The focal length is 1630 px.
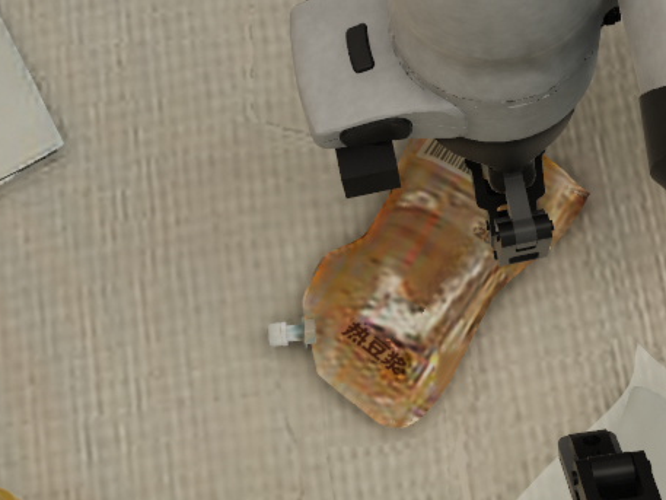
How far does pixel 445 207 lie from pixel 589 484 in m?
0.415

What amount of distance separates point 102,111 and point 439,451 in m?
0.303

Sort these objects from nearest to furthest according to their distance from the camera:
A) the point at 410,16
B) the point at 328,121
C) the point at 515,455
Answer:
the point at 410,16 → the point at 328,121 → the point at 515,455

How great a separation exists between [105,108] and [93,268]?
4.17 inches

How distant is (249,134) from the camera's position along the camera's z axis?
1013 mm

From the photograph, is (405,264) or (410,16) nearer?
(410,16)

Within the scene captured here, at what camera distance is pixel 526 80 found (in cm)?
64.5

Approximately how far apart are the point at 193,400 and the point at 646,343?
0.877ft

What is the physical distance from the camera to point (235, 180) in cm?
100.5

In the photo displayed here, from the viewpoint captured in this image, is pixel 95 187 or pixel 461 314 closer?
pixel 461 314

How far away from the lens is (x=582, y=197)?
97.1 cm

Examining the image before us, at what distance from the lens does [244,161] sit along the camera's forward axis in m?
1.008

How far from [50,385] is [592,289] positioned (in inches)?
12.91

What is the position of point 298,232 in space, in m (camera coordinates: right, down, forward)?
(-0.021, -0.011, 0.990)

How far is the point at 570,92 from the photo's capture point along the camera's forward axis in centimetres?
67.8

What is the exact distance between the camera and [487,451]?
939 millimetres

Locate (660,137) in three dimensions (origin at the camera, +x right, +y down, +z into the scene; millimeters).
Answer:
(115, -40, 575)

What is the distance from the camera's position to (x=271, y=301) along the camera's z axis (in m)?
0.979

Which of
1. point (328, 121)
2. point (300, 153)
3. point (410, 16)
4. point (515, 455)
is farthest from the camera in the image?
point (300, 153)

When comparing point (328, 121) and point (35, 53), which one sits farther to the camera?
point (35, 53)

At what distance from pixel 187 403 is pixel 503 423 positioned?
186 mm

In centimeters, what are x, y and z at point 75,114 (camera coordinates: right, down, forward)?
(-16.4, -8.6, 102.9)

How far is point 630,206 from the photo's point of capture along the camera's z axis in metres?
0.975
